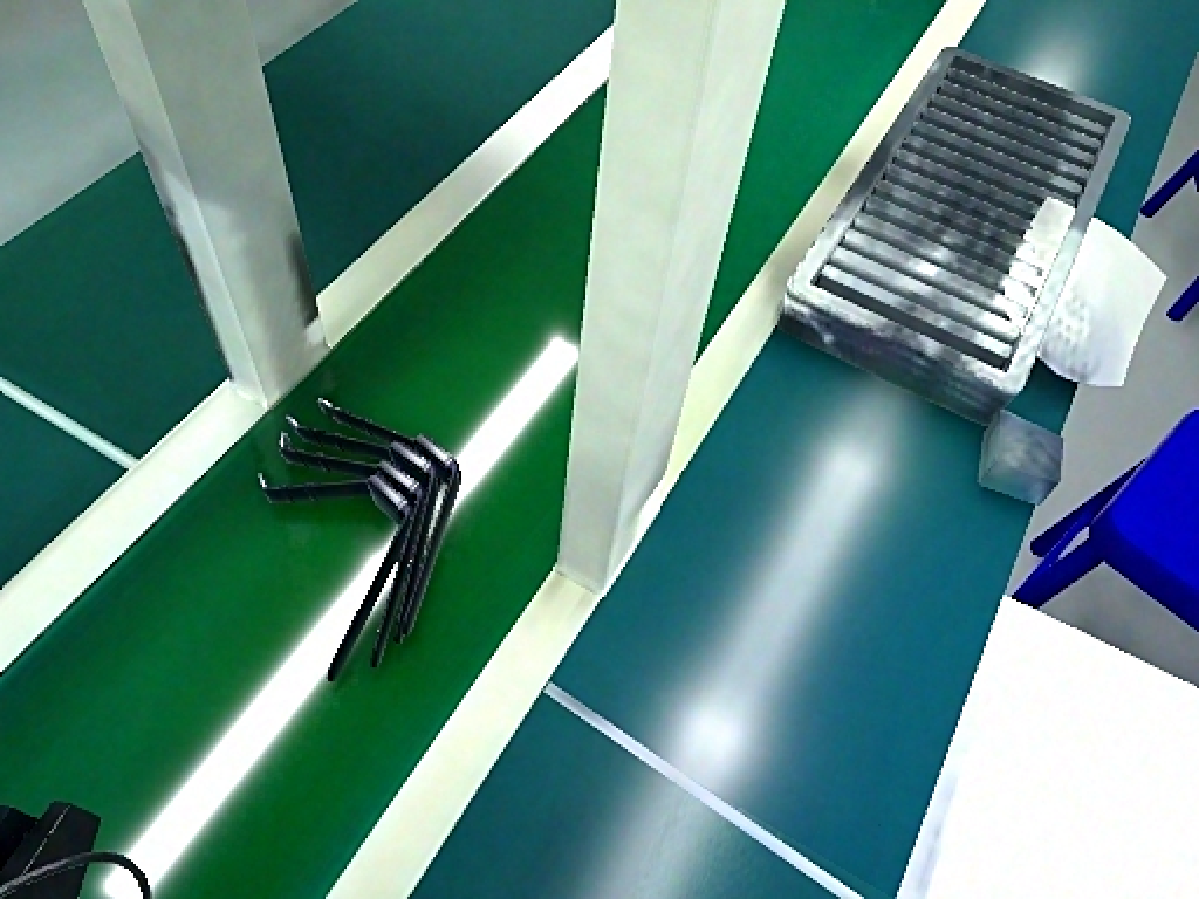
The small grey block near x=1015, y=445 is approximately 6.2 cm in width.
As the crow flies, the black watch near x=408, y=457 to the grey tray near x=958, y=197 is 56.3 cm.
